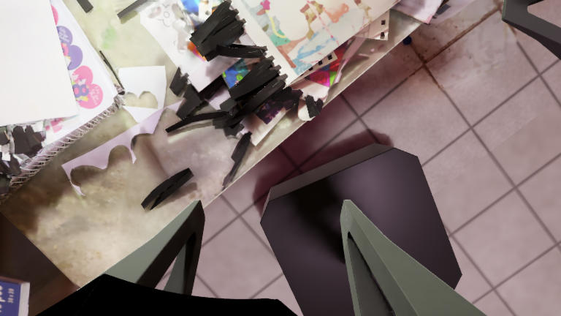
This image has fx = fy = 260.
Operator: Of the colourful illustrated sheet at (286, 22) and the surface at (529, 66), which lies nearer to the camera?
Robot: the colourful illustrated sheet at (286, 22)
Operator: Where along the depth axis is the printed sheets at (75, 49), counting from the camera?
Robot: approximately 30.0 centimetres
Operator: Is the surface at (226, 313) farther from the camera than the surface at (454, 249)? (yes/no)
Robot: no
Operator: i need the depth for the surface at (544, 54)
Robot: approximately 108.6 centimetres
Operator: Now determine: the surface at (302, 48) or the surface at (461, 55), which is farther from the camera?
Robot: the surface at (461, 55)
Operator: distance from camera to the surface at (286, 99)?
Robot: approximately 32.6 centimetres
